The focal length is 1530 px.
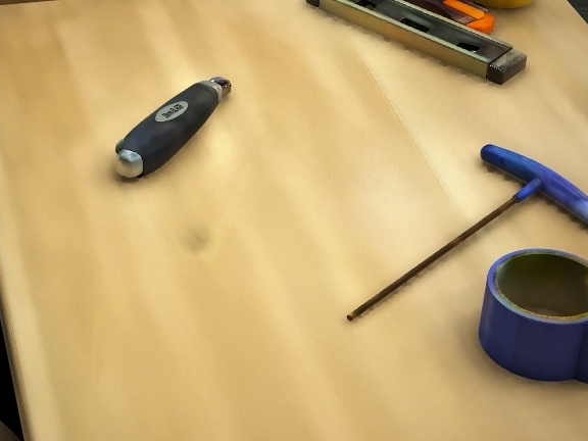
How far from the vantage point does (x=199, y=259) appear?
3.741 ft

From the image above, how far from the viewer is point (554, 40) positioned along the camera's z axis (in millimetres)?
1436

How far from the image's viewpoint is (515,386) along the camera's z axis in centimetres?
104.5

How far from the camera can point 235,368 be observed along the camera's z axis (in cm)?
104.6

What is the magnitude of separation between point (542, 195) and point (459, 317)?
0.581 feet

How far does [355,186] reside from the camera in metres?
1.227

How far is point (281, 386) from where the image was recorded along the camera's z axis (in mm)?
1033

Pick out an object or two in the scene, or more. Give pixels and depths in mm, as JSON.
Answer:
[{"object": "blue tape roll", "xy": [579, 342], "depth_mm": 1033}, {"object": "utility knife", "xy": [168, 138], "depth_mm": 1227}]

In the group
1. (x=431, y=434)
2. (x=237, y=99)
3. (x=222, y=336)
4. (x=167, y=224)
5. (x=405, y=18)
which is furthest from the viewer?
(x=405, y=18)

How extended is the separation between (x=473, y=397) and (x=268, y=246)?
8.34 inches

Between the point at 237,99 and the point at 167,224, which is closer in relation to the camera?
the point at 167,224

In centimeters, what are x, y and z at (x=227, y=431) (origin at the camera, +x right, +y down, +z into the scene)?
(-4.4, 13.7, 99.6)

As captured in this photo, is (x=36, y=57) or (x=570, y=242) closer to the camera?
(x=570, y=242)

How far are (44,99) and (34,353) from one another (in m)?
0.328

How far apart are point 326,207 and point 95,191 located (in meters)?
0.182

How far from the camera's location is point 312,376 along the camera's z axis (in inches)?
41.07

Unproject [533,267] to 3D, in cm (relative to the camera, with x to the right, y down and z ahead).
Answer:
(17.1, 3.4, 109.3)

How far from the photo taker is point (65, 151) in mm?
1246
